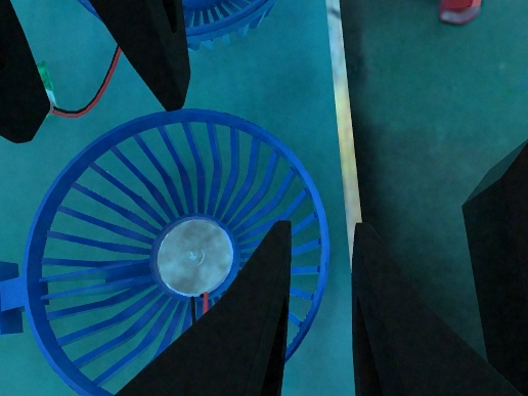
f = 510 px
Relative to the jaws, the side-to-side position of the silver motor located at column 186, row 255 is 41 mm left.
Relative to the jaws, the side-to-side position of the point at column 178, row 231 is 47 mm left.
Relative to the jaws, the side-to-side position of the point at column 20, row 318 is 87 mm left.
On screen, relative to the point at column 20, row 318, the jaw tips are higher.
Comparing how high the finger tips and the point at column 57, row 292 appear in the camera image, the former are higher.
